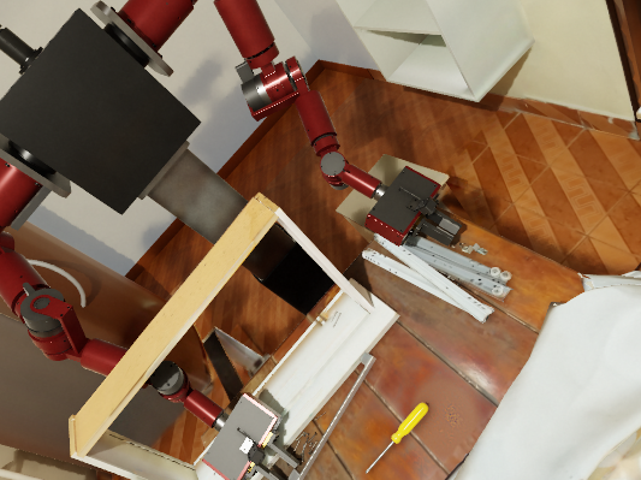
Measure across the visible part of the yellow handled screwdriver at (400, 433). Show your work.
Real size ~ 15.8 cm
Edge pixels: (365, 473), (426, 404)
Apparent size = sqrt((426 - 365)**2 + (473 - 404)**2) = 92 px
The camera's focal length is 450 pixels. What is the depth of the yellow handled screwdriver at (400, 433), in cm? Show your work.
Distance = focal length * real size / apparent size = 450 * 15.8 / 92 = 77.3 cm
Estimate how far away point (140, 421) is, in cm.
226.7
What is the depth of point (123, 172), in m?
0.985
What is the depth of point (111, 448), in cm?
83.0
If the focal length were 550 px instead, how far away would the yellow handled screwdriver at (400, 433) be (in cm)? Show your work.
Distance = focal length * real size / apparent size = 550 * 15.8 / 92 = 94.5 cm
